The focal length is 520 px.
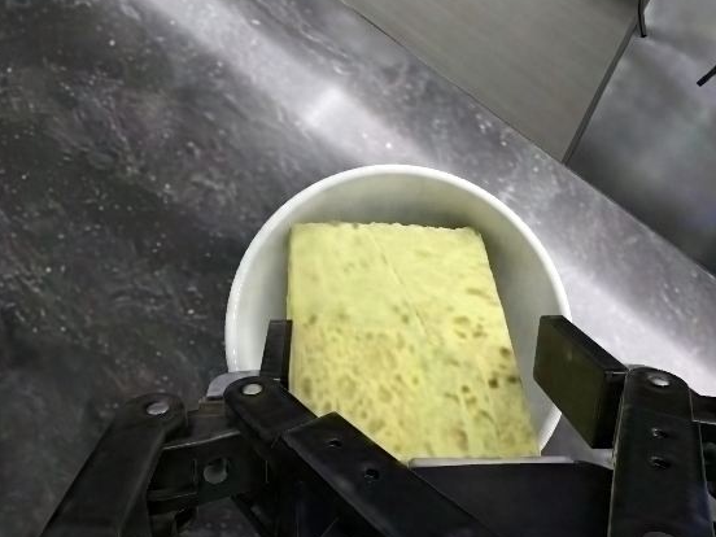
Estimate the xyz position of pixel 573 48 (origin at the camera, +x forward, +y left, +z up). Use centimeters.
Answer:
(124.5, -51.5, 52.6)

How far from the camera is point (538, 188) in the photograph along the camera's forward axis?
25.1cm

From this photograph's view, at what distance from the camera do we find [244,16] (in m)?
0.257

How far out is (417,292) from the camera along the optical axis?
181 mm

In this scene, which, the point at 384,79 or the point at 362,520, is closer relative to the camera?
the point at 362,520

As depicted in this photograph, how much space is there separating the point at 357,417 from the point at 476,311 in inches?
2.22

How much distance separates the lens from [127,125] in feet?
0.776

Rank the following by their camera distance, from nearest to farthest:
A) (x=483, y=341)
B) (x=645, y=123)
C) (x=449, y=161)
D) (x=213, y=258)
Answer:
(x=483, y=341) < (x=213, y=258) < (x=449, y=161) < (x=645, y=123)

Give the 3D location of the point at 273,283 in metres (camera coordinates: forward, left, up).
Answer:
(0.198, 0.032, -0.006)

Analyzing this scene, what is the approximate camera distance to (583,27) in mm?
1263

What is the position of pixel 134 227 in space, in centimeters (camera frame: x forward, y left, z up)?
(22.6, 9.8, 1.8)

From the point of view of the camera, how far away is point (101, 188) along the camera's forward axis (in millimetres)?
228

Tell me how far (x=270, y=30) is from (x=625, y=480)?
24.6 centimetres

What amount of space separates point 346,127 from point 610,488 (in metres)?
0.196

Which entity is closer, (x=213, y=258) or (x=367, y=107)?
(x=213, y=258)

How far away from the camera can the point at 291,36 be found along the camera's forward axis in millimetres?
257

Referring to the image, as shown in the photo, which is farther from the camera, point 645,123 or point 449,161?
point 645,123

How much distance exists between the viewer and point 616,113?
0.374 metres

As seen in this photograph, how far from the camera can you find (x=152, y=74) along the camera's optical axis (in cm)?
24.4

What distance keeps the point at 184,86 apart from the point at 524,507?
23.1 cm

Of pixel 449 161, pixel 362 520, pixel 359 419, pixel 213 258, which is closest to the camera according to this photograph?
pixel 362 520

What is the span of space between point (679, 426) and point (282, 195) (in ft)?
0.588

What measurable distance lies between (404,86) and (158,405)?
8.11 inches
